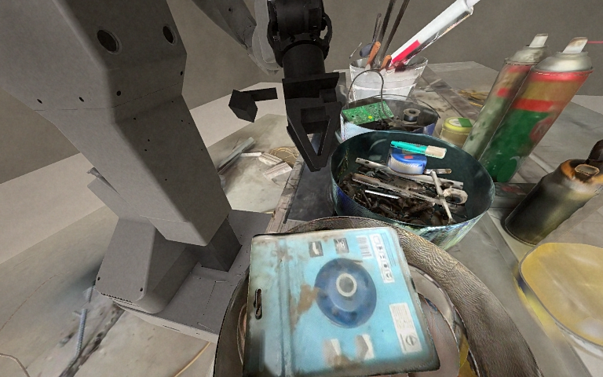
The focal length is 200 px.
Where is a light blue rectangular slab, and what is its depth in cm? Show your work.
Pixel: (321, 306)
Edge pixels: (246, 309), (419, 299)
Size in pixels = sqrt((419 - 246)^2 + (309 - 299)^2) = 173 px
True size: about 20.4 cm
Distance from the camera = focal length * true size / size in pixels = 200 * 20.4 / 173 = 23.6 cm
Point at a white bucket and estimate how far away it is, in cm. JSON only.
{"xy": [402, 66], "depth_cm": 66.5}
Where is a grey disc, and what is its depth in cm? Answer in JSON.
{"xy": [444, 340], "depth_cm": 21.4}
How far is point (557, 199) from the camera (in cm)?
26.4
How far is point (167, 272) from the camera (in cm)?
66.3
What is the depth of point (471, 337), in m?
0.235
